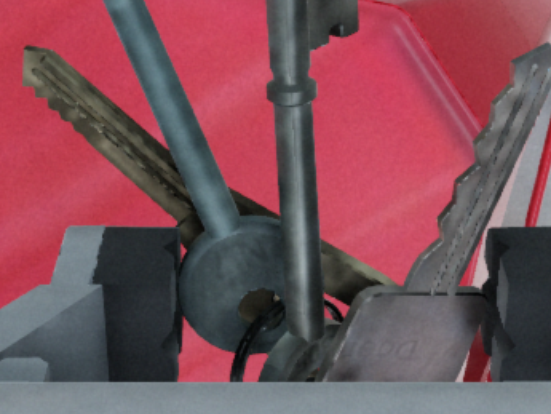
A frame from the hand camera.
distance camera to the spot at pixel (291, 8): 14.8 centimetres
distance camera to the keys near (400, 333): 16.8 centimetres
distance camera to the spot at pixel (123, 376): 16.2 centimetres
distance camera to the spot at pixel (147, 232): 16.7 centimetres
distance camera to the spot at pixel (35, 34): 36.0 centimetres
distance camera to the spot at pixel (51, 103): 16.8 centimetres
